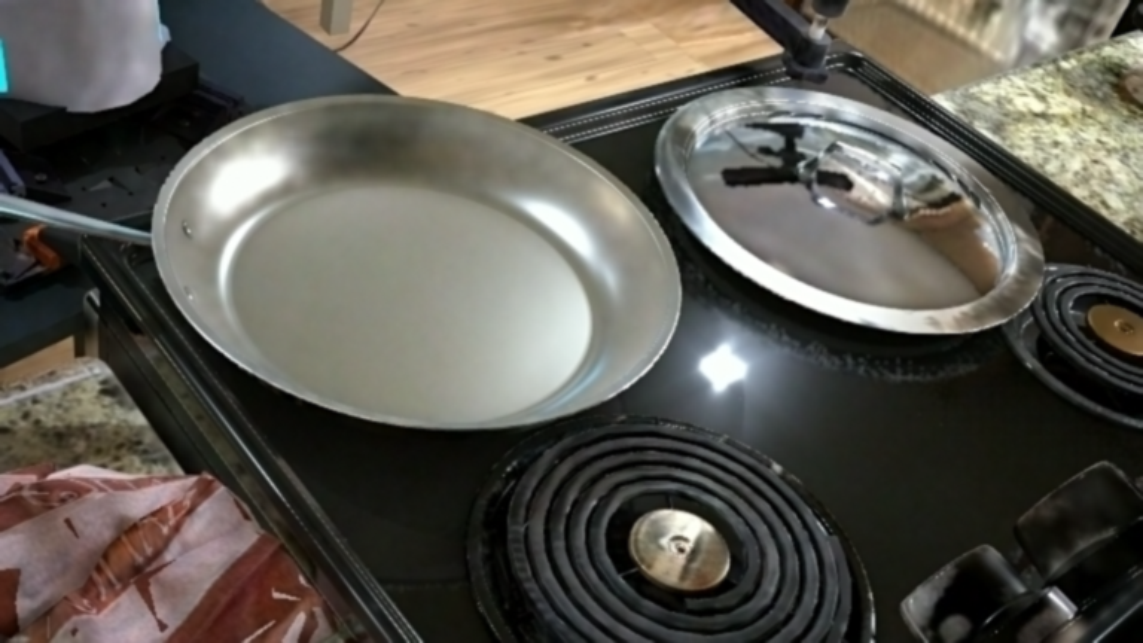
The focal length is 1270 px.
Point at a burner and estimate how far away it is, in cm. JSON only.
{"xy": [682, 548], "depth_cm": 68.9}
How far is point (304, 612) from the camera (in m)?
0.616
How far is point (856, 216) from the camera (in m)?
0.956
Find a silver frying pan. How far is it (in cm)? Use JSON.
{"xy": [390, 252], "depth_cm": 81.7}
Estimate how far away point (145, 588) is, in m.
0.579
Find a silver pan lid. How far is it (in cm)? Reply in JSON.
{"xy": [817, 237], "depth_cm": 93.3}
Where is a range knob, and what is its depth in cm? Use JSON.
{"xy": [1005, 600], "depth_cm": 41.5}
